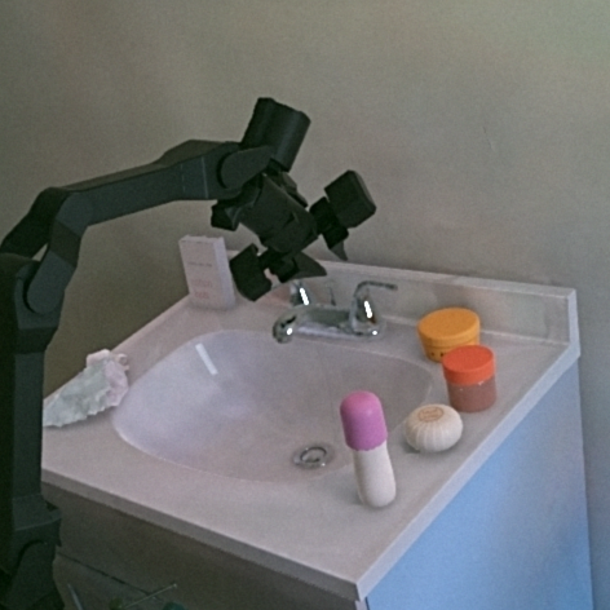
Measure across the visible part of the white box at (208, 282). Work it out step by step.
Physical span ≈ 11.2 cm
Edge pixels: (199, 235), (214, 309)
Apparent span = √((214 − 199)² + (309 − 235)²) = 76 px
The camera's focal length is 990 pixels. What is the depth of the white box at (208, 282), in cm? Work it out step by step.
Distance = focal length × physical span ÷ apparent span = 990 × 11.2 ÷ 76 = 145.9 cm
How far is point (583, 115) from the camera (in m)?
1.022
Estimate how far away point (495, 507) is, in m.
1.114
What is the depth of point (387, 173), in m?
1.228
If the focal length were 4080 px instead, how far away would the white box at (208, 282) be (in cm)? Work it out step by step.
Distance = focal length × physical span ÷ apparent span = 4080 × 11.2 ÷ 76 = 601.3 cm
